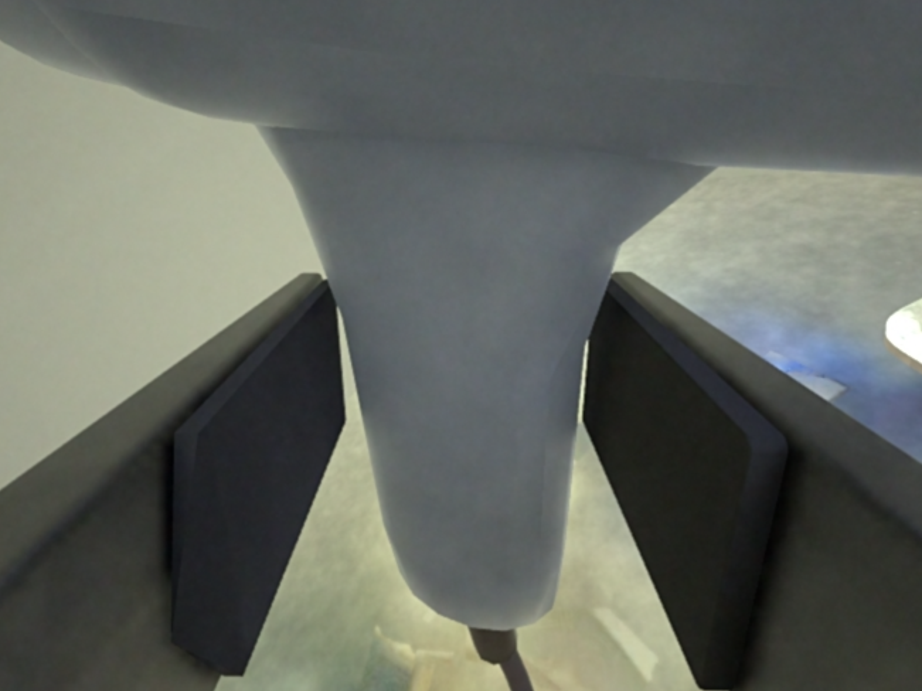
Input: up/down in my cam frame to face the power cord
Output: down
Input: What forward advance puts the fingertips level with the power cord, in cm?
Output: 1.4
Input: lateral delta fingertips to the power cord
Measure in cm. Positive means right.
Output: 1.8
